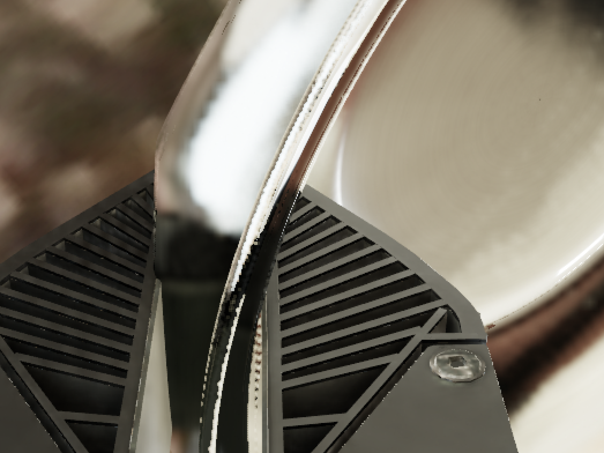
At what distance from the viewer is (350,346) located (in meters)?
0.114

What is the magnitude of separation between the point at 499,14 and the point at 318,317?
7.2 cm

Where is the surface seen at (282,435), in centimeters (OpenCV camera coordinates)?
(-0.2, 2.0, 10.1)

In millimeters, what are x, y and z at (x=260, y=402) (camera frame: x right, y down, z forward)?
(-7, 31, 182)

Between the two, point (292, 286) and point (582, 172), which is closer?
point (292, 286)

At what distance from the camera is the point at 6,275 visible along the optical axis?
12.5 centimetres

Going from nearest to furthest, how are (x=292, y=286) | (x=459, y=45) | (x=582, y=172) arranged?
(x=292, y=286) < (x=459, y=45) < (x=582, y=172)

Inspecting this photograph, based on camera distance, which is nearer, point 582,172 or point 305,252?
point 305,252

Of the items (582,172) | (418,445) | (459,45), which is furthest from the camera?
(582,172)

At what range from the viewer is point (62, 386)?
11.1cm

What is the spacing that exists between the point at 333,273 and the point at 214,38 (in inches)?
1.29

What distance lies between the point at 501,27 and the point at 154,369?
0.289ft

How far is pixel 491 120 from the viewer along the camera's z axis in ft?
0.600

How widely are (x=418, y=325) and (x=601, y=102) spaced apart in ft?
0.310

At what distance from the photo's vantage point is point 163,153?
0.117 m

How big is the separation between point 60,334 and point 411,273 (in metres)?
0.043

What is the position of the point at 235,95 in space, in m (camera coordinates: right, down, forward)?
(-0.007, -0.014, 0.110)

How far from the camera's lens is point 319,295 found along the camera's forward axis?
0.406 feet

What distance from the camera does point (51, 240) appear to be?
13.3cm

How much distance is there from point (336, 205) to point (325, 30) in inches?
1.59

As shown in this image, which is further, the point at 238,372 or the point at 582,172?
the point at 582,172

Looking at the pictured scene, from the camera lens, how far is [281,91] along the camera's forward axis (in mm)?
107

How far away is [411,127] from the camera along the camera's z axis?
172 mm
